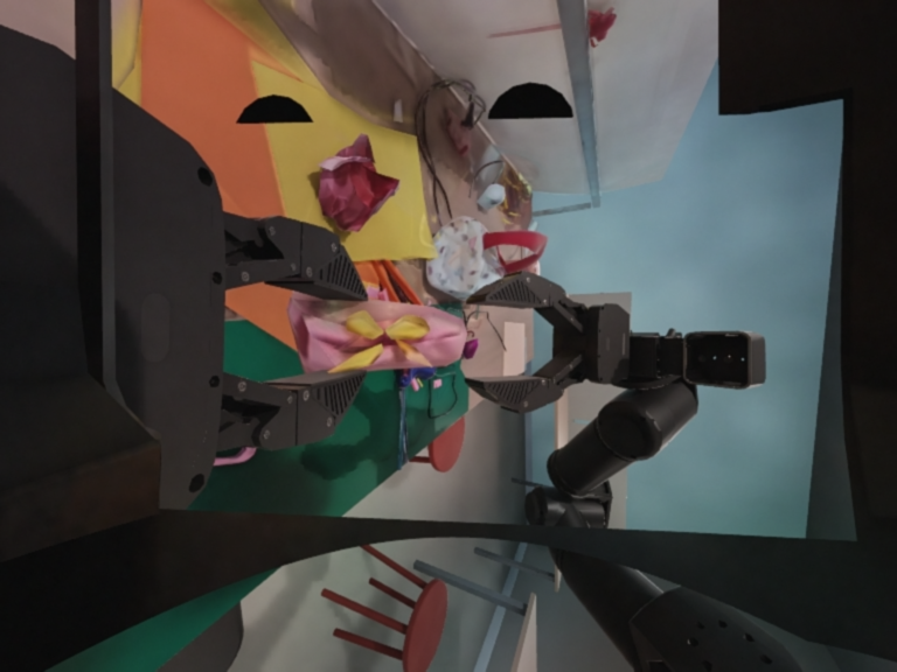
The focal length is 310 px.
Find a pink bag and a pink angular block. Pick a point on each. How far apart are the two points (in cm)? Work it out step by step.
Pink bag: pixel (325, 343), depth: about 19.5 cm
Pink angular block: pixel (452, 123), depth: about 68.9 cm
Gap in the image plane: about 48.5 cm
Depth gap = 68.9 - 19.5 = 49.4 cm
Total distance = sqrt(gap in the image plane^2 + depth gap^2) = sqrt(48.5^2 + 49.4^2) = 69.2 cm
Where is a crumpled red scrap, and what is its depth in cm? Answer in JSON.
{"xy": [600, 19], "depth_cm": 44.6}
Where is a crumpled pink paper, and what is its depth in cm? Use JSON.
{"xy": [352, 180], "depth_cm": 39.3}
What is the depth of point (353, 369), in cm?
19.4
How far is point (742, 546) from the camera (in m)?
0.014
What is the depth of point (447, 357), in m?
0.237
